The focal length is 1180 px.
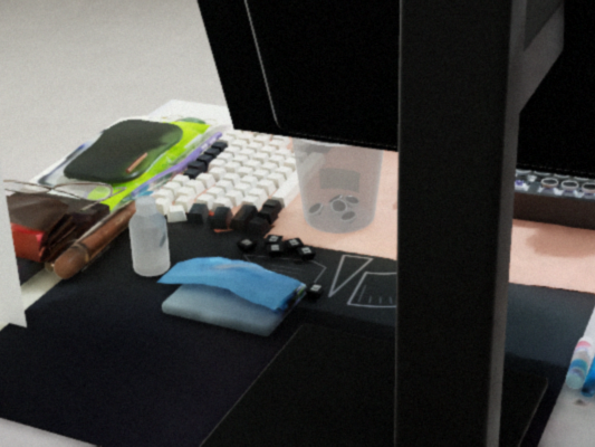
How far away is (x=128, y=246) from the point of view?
1112 mm

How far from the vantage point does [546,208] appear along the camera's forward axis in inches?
44.10

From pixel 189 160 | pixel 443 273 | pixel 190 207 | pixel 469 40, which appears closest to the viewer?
pixel 469 40

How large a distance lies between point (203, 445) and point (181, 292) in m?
0.212

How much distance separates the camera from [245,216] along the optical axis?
3.728 feet

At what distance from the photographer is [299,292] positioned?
3.314 feet

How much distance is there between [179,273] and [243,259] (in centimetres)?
7.9

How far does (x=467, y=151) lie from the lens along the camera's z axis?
67.1 centimetres

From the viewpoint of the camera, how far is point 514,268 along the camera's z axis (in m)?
1.051

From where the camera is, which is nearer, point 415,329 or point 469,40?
point 469,40

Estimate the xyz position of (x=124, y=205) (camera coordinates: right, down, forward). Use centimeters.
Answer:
(-16.7, -1.8, 114.5)

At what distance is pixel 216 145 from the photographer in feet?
4.225

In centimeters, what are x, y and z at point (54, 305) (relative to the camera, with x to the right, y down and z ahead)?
(-20.9, 7.1, 102.1)

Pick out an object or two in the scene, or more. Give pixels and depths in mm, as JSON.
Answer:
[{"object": "long white keycap", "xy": [293, 183], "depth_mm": 1198}, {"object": "dark spare keycap", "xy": [246, 212], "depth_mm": 1143}, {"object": "blue soft pack", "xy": [213, 269], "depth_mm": 1022}, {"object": "small translucent bottle", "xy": [149, 230], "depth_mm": 1038}, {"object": "glasses", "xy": [75, 189], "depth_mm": 1141}]

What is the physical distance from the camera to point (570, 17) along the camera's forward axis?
785 mm

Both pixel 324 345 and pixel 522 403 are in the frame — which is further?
pixel 324 345

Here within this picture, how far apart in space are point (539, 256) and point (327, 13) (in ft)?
1.107

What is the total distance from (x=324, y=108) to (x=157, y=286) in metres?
0.231
